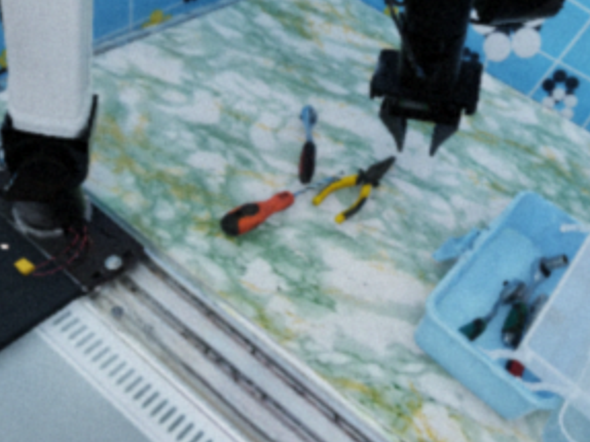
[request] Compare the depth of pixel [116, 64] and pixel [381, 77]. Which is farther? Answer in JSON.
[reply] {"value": "pixel [116, 64]"}
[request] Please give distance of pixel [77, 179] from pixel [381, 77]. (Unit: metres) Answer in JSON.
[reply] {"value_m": 0.295}
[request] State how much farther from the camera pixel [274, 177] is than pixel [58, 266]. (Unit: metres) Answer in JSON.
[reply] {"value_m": 0.137}
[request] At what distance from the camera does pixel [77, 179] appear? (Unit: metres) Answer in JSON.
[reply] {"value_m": 0.472}
